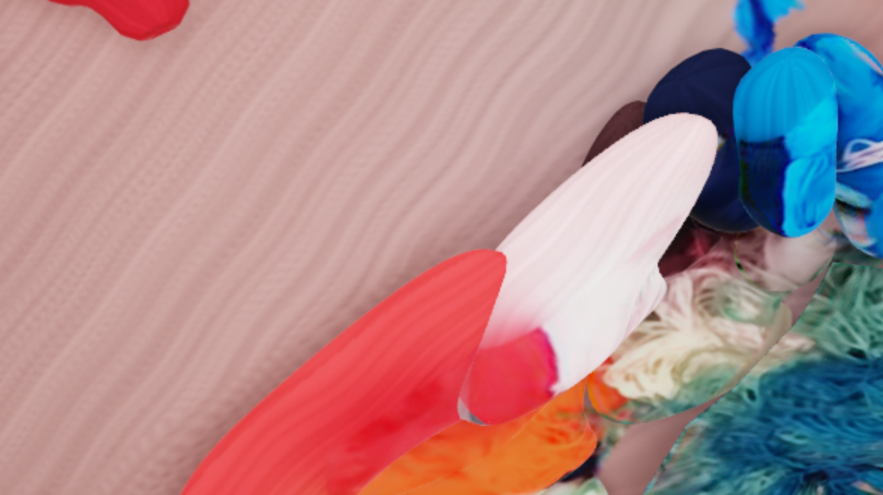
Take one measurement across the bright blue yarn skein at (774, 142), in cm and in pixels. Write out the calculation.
True size ≈ 5.8 cm
Edge pixels: (735, 142), (836, 142)
Apparent size = 836 - 735 = 101 px
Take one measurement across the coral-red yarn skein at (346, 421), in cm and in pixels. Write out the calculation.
True size ≈ 8.1 cm
Edge pixels: (301, 366), (385, 467)
Apparent size = √((385 - 301)² + (467 - 366)²) = 131 px
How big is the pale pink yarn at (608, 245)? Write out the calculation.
True size ≈ 21.4 cm
Edge pixels: (459, 394), (717, 137)
Apparent size = √((717 - 459)² + (394 - 137)²) = 364 px
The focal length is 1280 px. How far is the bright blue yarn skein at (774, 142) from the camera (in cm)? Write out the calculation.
Depth = focal length · true size / apparent size = 1280 · 5.8 / 101 = 73.5 cm
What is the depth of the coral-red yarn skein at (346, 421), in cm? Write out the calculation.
Depth = focal length · true size / apparent size = 1280 · 8.1 / 131 = 79.1 cm
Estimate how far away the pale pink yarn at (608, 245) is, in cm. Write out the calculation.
Depth = focal length · true size / apparent size = 1280 · 21.4 / 364 = 75.3 cm
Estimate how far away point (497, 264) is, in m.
0.734
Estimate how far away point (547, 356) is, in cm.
75.0
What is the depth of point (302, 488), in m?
0.753
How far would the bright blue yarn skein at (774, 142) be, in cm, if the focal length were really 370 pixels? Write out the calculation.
Depth = focal length · true size / apparent size = 370 · 5.8 / 101 = 21.2 cm
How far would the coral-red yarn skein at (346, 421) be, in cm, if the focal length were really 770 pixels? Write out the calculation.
Depth = focal length · true size / apparent size = 770 · 8.1 / 131 = 47.6 cm
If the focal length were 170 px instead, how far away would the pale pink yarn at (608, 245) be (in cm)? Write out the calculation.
Depth = focal length · true size / apparent size = 170 · 21.4 / 364 = 10.0 cm
